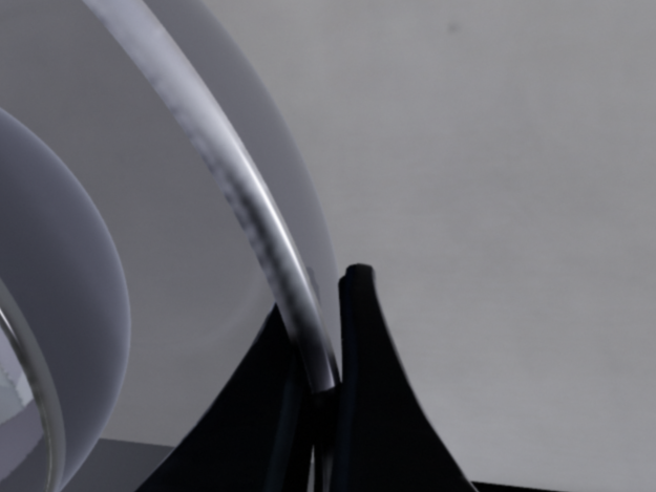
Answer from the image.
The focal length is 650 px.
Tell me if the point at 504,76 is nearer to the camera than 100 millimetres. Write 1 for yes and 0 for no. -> 0
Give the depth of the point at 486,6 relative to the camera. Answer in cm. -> 16.9 centimetres or so.
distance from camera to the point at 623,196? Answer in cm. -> It's roughly 17.9 centimetres from the lens.
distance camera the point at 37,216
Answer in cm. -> Depth: 14.6 centimetres.
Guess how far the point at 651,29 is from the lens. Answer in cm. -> Depth: 15.7 centimetres.
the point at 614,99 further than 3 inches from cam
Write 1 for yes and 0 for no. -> 1
